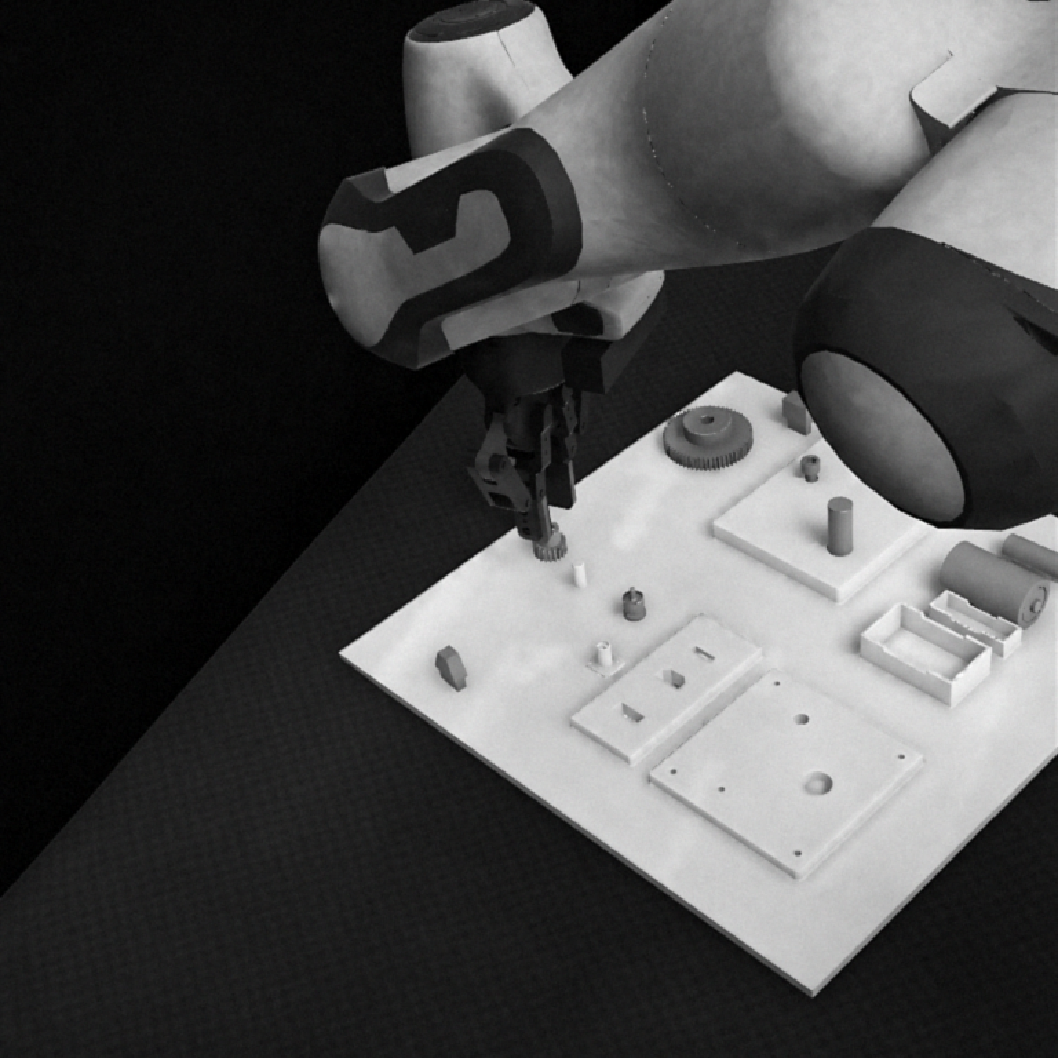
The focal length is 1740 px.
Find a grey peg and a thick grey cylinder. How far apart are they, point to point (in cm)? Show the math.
Grey peg: pixel (838, 510), depth ≈ 108.1 cm
Thick grey cylinder: pixel (999, 588), depth ≈ 104.1 cm
Offset in the image plane ≈ 10.1 cm
Depth offset = 108.1 − 104.1 = 4.0 cm
Total distance = √(offset in the image plane² + depth offset²) = √(10.1² + 4.0²) = 10.9 cm
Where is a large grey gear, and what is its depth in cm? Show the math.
Location: (701, 448)
Edges: (664, 442), (751, 433)
Size in the image = √((751 − 664)² + (442 − 433)²) = 87 px
Actual size ≈ 6.1 cm
Depth = focal length × actual size / size in the image = 1740 × 6.1 / 87 = 122.0 cm
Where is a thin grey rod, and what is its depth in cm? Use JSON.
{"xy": [1022, 551], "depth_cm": 108.7}
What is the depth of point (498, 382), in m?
1.028
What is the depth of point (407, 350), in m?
0.857
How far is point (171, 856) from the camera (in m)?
1.001
